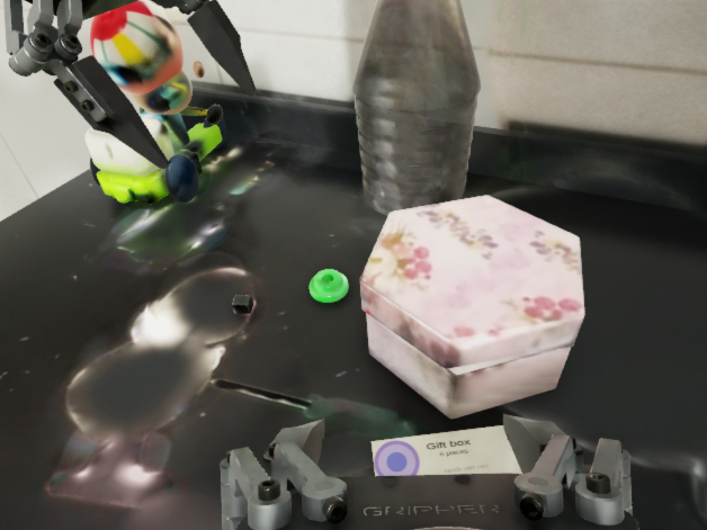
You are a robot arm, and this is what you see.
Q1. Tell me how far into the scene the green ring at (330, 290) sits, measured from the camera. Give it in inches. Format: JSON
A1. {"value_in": 15.0}

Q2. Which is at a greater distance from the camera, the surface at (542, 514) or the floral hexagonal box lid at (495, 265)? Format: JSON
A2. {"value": "floral hexagonal box lid at (495, 265)"}

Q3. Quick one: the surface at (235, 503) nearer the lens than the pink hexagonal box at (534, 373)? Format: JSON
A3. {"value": true}

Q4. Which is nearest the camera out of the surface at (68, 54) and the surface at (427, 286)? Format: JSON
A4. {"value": "surface at (68, 54)"}

